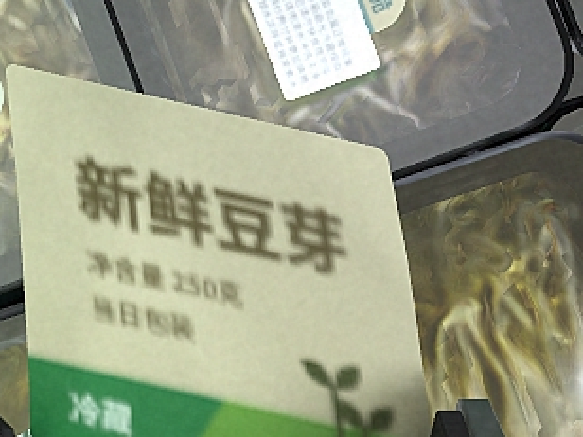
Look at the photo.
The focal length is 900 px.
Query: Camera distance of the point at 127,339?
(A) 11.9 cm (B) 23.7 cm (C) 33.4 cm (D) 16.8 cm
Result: (A)
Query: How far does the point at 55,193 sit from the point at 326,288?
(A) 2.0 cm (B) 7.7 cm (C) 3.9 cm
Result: (C)
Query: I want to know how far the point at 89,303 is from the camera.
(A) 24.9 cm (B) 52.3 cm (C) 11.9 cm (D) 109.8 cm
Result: (C)
